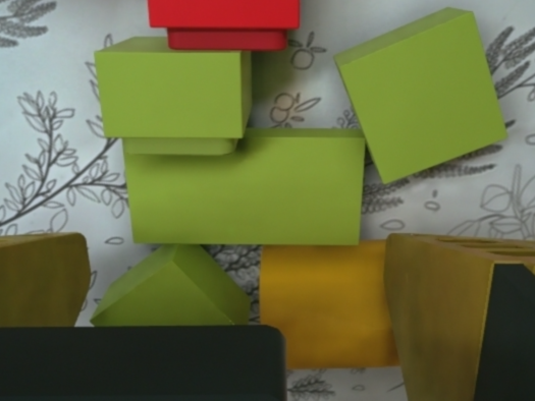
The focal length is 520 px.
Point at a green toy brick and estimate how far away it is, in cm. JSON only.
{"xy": [427, 75], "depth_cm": 12.1}
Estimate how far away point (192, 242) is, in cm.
14.8
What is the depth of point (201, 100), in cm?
11.6
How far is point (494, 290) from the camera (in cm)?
6.5
